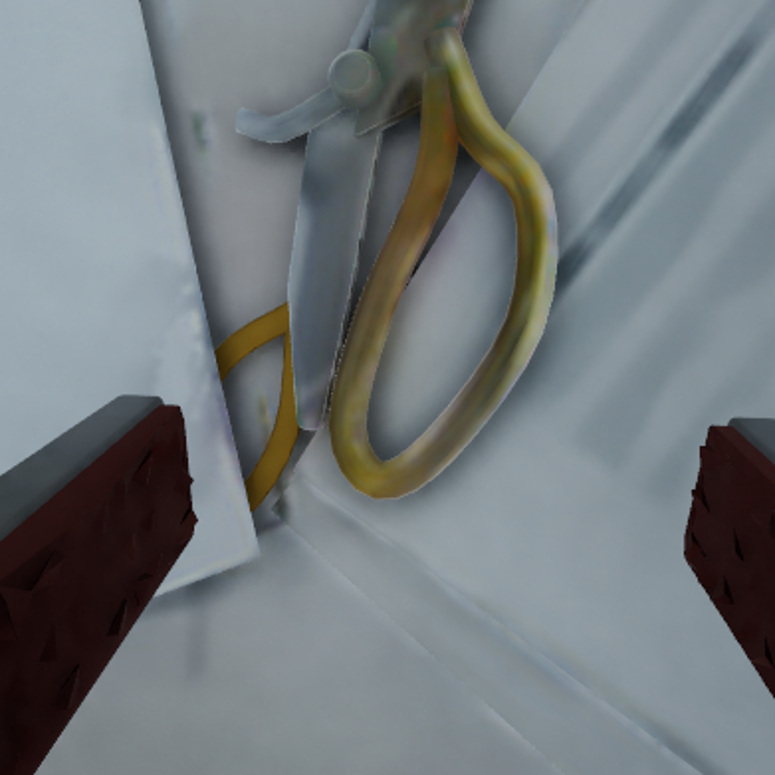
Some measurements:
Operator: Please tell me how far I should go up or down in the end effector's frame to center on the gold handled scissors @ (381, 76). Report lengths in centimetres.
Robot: 5.6 cm up
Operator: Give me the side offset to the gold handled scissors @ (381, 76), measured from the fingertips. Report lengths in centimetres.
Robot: 1.7 cm left
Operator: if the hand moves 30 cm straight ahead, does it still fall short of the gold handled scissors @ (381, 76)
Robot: no
